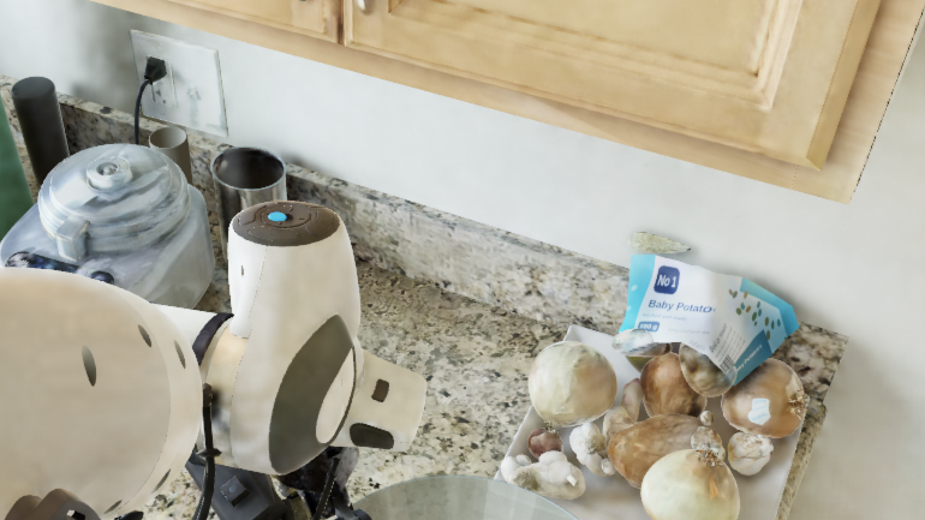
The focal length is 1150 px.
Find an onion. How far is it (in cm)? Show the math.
Position in the image: (559, 390)
Edges: (529, 396), (613, 368)
Span in the image = √((613 - 529)² + (396 - 368)²) = 89 px
True span ≈ 9.1 cm
Distance = focal length × true span / span in the image = 1150 × 9.1 / 89 = 117.6 cm
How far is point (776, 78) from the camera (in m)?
0.715
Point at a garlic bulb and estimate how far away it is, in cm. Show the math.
Position in the image: (594, 446)
Edges: (580, 426), (605, 476)
Span in the image = √((605 - 580)² + (476 - 426)²) = 56 px
True span ≈ 5.8 cm
Distance = focal length × true span / span in the image = 1150 × 5.8 / 56 = 119.1 cm
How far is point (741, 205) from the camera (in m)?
1.167
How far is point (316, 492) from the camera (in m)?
0.881
